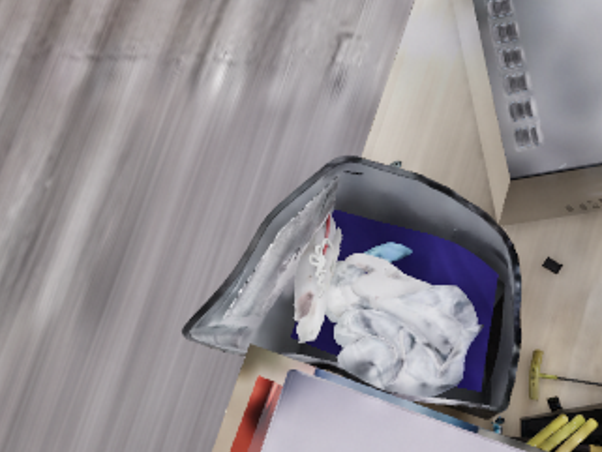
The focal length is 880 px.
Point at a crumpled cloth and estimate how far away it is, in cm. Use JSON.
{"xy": [391, 351], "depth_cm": 114.1}
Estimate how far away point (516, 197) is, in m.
1.281
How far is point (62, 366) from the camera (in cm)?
246.7
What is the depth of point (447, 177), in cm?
149.3
